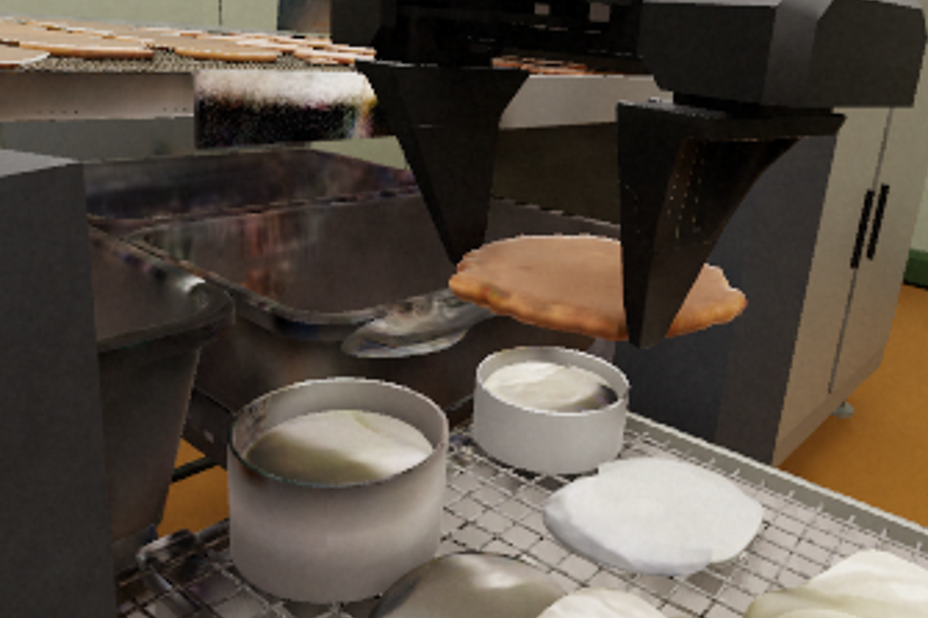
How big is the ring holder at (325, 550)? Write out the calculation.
Actual size: about 12.7 cm
Edge pixels: (230, 491), (442, 491)
Size in the image = 442 - 230 = 212 px
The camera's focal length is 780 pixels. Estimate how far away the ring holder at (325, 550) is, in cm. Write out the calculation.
Distance = focal length * actual size / size in the image = 780 * 12.7 / 212 = 46.7 cm
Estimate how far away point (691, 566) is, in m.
0.53
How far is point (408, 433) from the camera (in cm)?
54.1
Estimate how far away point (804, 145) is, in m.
0.75
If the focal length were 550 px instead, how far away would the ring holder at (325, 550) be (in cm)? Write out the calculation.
Distance = focal length * actual size / size in the image = 550 * 12.7 / 212 = 32.9 cm
